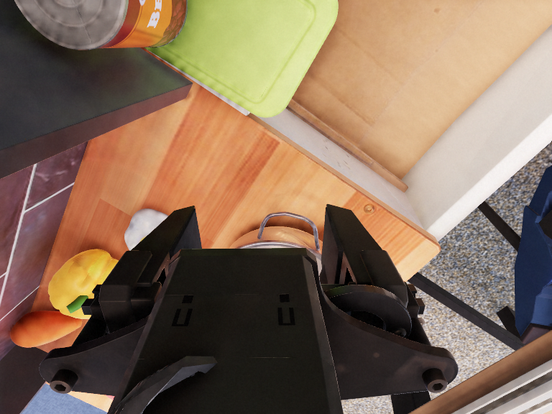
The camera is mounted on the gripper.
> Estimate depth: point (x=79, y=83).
4.7 in.
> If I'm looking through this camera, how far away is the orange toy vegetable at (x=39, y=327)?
11.3 in.
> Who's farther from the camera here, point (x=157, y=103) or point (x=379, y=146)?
Point (x=379, y=146).
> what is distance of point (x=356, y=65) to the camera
10.6 in.
